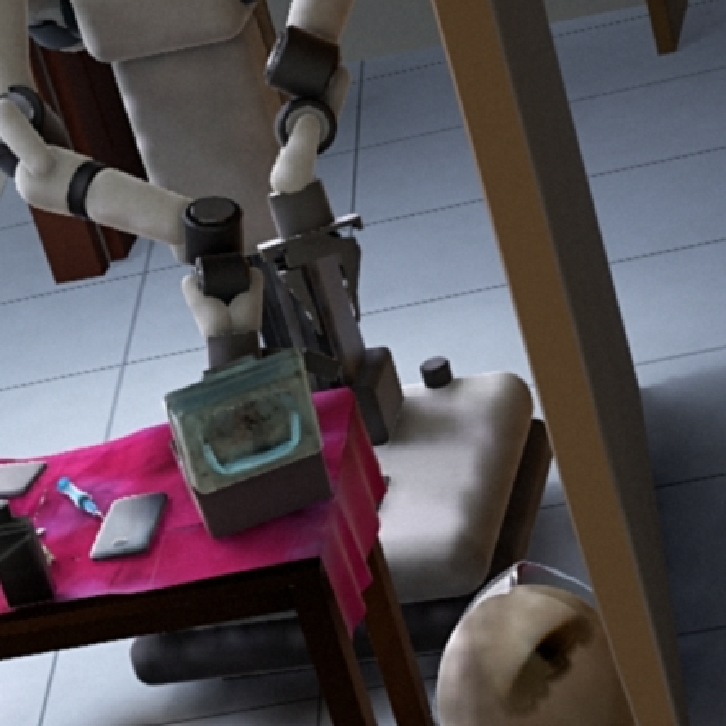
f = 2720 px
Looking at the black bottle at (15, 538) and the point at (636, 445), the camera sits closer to the black bottle at (15, 538).
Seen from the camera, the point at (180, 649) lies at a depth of 11.1 ft.
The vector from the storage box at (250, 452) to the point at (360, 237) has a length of 6.4 ft.
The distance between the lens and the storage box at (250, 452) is 9.1 ft.
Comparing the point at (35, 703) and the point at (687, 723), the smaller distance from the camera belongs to the point at (687, 723).
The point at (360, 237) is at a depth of 15.5 ft.
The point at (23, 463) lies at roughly 10.3 ft from the camera.
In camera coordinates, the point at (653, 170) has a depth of 15.2 ft.
